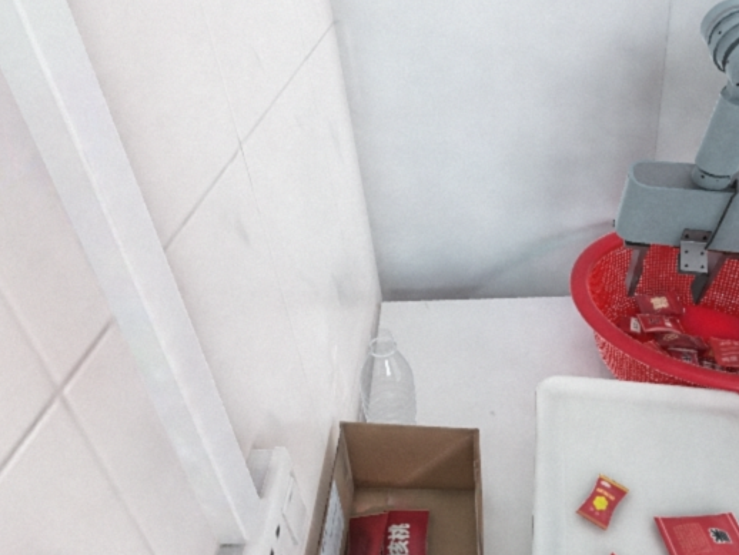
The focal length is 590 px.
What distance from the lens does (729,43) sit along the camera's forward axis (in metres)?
0.523

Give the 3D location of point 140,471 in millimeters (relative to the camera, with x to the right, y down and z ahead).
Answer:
(-113, 95, 301)

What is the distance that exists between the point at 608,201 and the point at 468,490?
482 millimetres

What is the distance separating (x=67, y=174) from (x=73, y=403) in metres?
0.095

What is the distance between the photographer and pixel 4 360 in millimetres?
218

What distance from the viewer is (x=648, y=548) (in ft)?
1.709

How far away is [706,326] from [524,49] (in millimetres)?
480

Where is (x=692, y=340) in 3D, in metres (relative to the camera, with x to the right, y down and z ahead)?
(0.447, 0.085, 0.827)

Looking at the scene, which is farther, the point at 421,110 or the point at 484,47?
the point at 421,110

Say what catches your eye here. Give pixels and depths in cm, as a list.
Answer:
- red candy packet (658, 303): 89.3 cm
- white tray (725, 438): 60.0 cm

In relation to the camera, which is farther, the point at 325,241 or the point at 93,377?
the point at 325,241

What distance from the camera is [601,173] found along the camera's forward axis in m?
0.875

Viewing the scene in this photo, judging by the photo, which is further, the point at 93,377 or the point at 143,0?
the point at 143,0

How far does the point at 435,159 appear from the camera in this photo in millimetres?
910

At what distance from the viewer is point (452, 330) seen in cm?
93.6

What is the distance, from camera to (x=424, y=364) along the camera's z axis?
0.882m

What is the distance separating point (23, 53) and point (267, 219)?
0.292 metres

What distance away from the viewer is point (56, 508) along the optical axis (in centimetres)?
24.2
